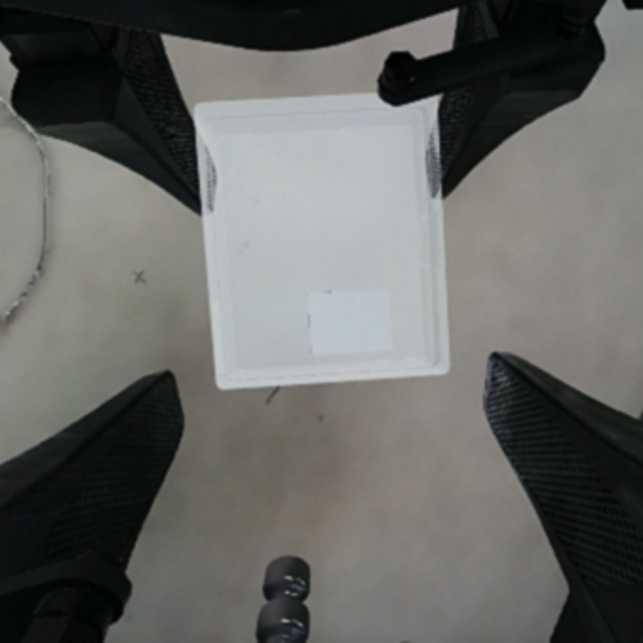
The width across the translucent case works out to 89 millimeters.
As far as I can tell, the translucent case is 142 millimeters from the camera.
